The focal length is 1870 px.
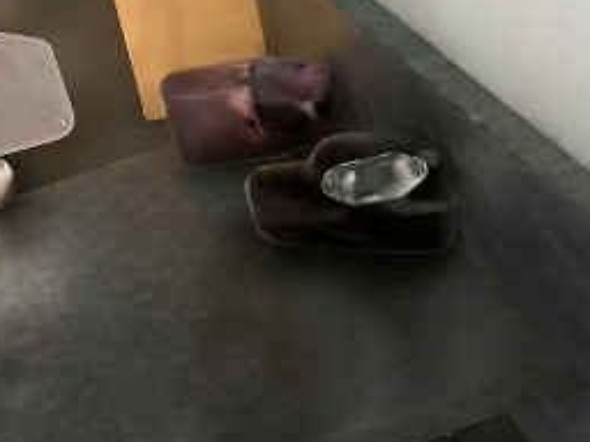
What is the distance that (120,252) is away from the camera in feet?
3.509

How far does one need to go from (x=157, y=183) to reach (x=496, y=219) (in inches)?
11.03

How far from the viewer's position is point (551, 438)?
84.4 centimetres

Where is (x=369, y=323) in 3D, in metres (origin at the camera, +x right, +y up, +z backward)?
(0.037, -0.052, -0.953)

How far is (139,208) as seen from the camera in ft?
3.647

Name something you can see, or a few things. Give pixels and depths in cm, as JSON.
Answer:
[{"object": "dark maroon pouch", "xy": [213, 118], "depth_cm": 110.7}, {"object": "dark brown block", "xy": [365, 194], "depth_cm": 93.0}]

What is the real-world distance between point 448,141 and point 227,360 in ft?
0.514

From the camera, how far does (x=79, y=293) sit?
1.038 meters

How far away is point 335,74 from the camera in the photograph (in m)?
1.114

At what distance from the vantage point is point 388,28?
1.015 m

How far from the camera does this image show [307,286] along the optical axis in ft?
3.267

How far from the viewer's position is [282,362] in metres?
0.938

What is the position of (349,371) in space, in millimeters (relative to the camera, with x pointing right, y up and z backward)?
(26, -73, -920)

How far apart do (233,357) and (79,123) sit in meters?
0.333
